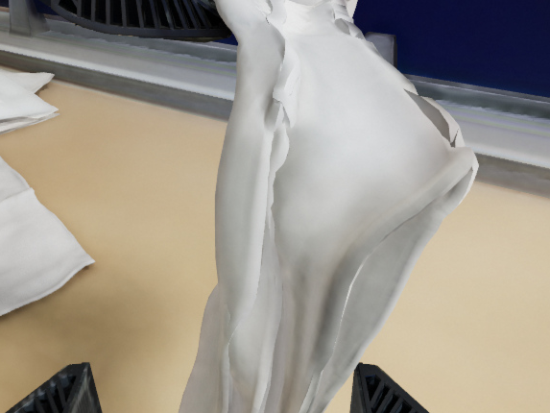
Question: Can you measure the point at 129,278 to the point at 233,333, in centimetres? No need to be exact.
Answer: The segment joining the point at 129,278 and the point at 233,333 has a length of 33 centimetres.

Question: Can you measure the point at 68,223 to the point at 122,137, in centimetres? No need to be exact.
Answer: The segment joining the point at 68,223 and the point at 122,137 has a length of 20 centimetres.

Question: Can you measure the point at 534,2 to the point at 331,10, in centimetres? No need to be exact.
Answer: The segment joining the point at 534,2 and the point at 331,10 has a length of 45 centimetres.

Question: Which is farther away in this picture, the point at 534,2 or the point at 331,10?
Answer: Comparing how far the point at 534,2 and the point at 331,10 are from the camera, the farther is the point at 534,2.

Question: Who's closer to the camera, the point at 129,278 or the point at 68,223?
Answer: Of the point at 129,278 and the point at 68,223, nearest the camera position is the point at 129,278.

